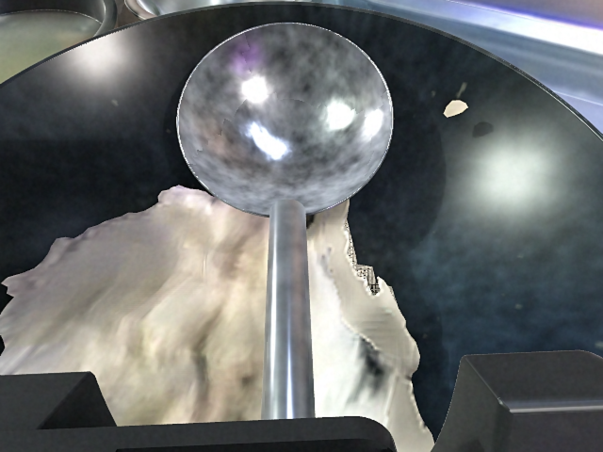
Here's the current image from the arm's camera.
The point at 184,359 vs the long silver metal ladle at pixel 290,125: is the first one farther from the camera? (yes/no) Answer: No.
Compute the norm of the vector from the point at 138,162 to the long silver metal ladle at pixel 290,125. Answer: Roughly 0.108 metres.
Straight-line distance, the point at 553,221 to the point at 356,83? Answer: Roughly 0.137 metres.
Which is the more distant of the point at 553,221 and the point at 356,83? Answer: The point at 356,83.
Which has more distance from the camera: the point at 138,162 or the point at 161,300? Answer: The point at 138,162.
